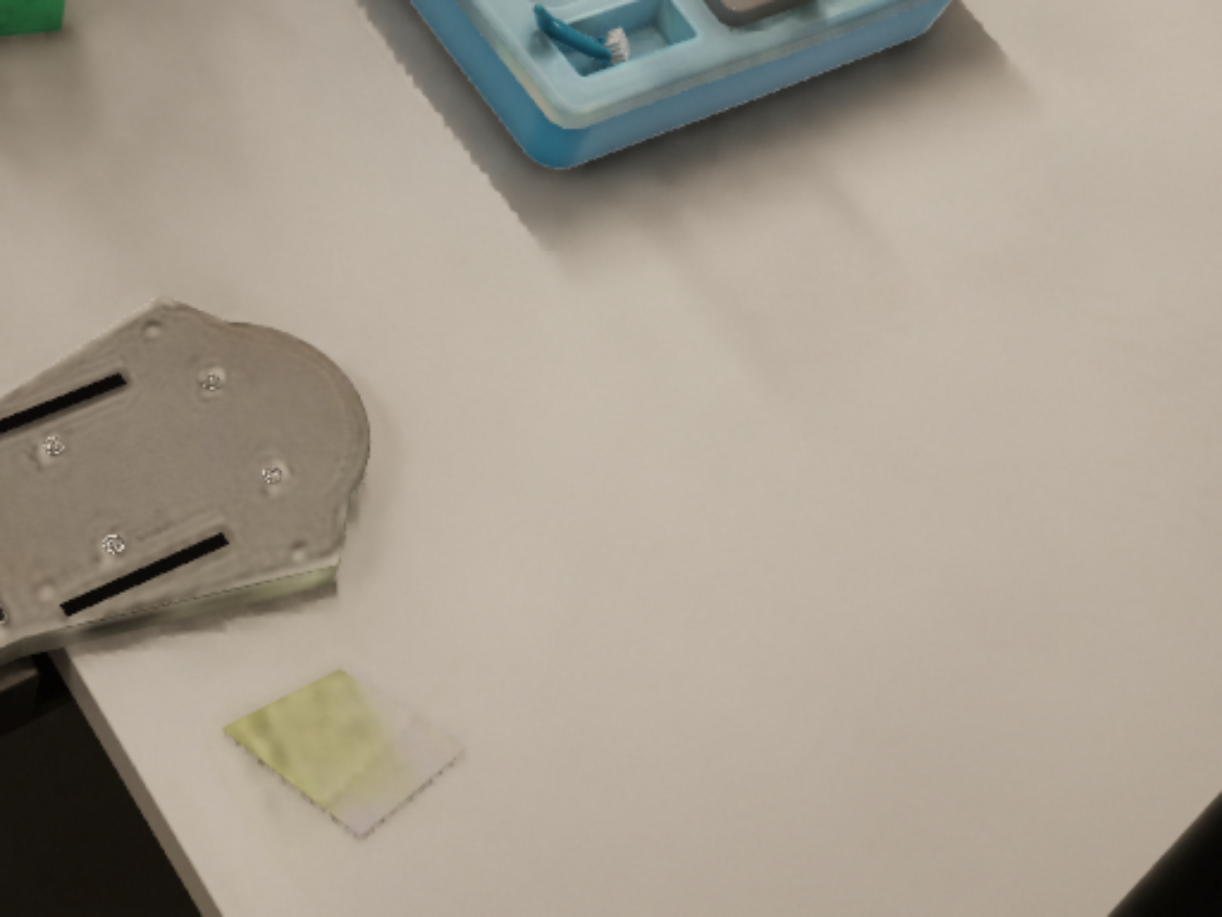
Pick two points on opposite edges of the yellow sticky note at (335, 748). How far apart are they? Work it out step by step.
Physical span ≈ 6.7 cm
Edges: (303, 791), (379, 693)
Span in pixels = √((379 - 303)² + (791 - 693)²) = 124 px
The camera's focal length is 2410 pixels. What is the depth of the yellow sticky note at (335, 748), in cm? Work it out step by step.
Depth = focal length · physical span / span in pixels = 2410 · 6.7 / 124 = 130.2 cm
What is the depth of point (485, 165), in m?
1.504
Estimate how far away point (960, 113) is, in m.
1.654
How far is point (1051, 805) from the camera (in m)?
1.338
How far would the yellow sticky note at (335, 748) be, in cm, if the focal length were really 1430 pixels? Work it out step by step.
Depth = focal length · physical span / span in pixels = 1430 · 6.7 / 124 = 77.3 cm
